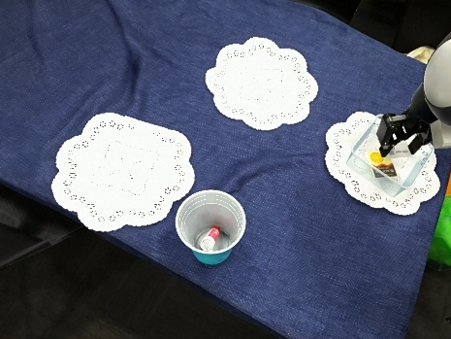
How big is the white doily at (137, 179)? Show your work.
Physical size ≈ 24.4 cm
Edge pixels: (57, 159), (187, 192)
Size in the image = √((187 − 57)² + (192 − 159)²) = 134 px
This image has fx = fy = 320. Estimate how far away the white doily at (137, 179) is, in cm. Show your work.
Distance from the camera = focal length × physical size / size in the image = 320 × 24.4 / 134 = 58.3 cm
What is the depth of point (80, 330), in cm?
112.9
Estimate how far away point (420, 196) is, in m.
0.65
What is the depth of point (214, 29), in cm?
80.5
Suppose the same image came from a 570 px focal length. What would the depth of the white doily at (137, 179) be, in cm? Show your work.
Distance from the camera = focal length × physical size / size in the image = 570 × 24.4 / 134 = 103.8 cm
